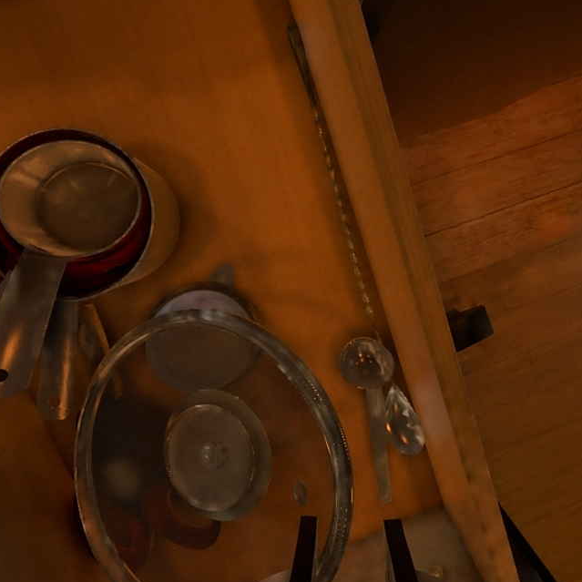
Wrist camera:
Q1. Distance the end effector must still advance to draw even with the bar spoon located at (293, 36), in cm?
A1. 5.4 cm

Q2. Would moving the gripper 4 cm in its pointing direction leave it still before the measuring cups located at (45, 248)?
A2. nope

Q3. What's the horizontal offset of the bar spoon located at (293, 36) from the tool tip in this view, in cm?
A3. 3.4 cm left

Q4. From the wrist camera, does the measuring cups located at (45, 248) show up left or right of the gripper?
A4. left

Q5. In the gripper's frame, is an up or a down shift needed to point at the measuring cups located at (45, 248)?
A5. up

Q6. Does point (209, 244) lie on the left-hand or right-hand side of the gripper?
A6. left

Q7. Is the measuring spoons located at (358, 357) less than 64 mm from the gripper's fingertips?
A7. nope

